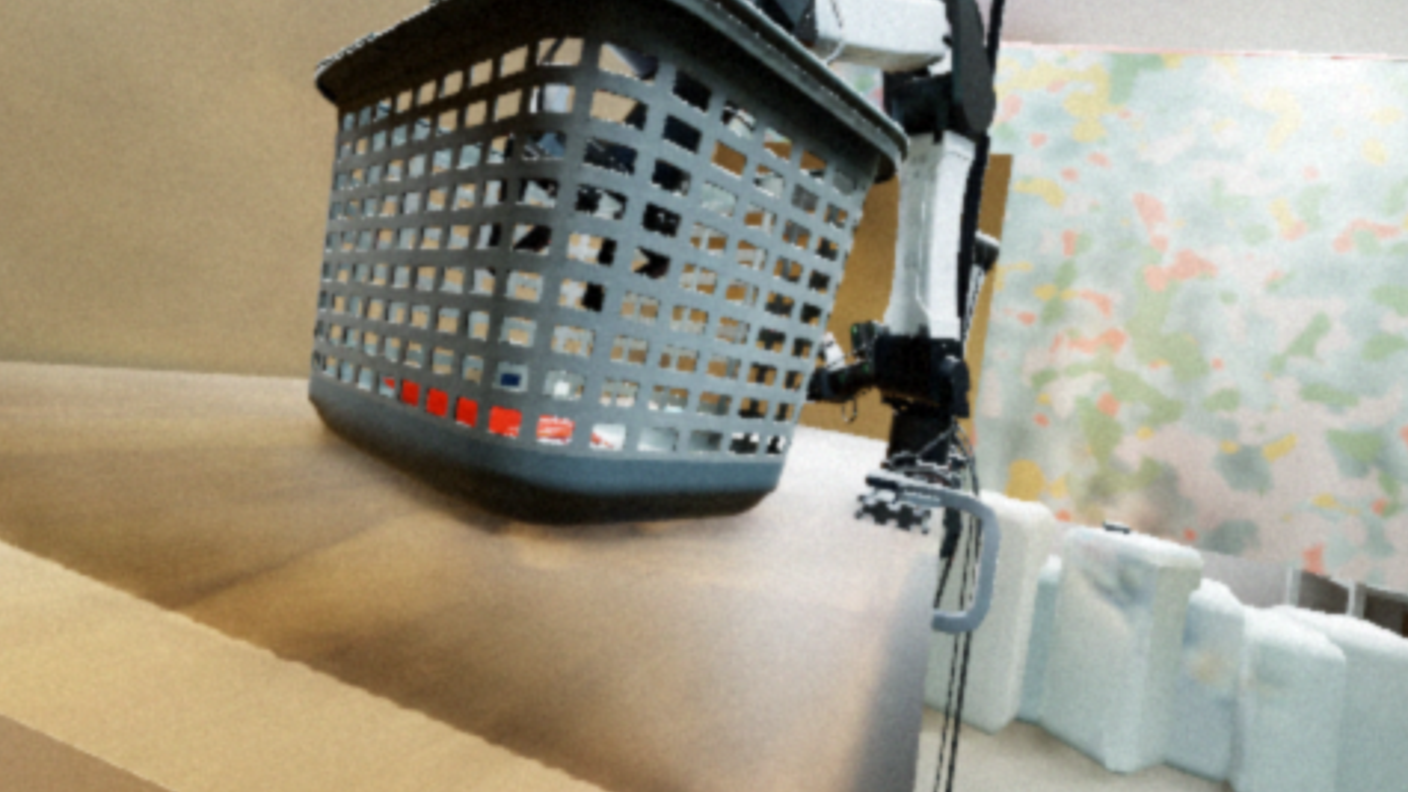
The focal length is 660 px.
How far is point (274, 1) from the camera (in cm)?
74.2
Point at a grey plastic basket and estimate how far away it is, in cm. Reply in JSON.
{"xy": [656, 7], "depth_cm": 31.9}
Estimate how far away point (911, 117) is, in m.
0.652
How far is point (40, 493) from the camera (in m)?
0.274
